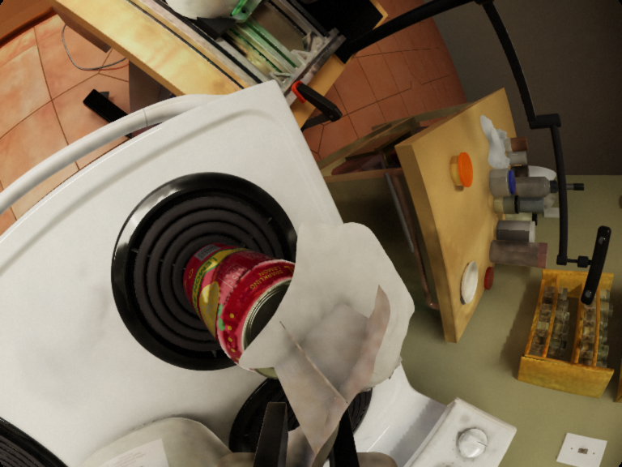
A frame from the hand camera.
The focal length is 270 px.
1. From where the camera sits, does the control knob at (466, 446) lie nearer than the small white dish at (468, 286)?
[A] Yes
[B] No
[A]
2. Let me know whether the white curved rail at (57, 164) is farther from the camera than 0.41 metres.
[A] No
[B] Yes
[A]
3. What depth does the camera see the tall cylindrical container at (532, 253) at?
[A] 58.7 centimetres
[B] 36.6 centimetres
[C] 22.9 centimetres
[A]
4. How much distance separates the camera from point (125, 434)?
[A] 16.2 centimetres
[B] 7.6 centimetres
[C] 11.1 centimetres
[A]
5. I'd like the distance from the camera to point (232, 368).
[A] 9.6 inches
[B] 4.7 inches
[A]
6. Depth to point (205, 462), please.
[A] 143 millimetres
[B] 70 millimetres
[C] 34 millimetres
[A]
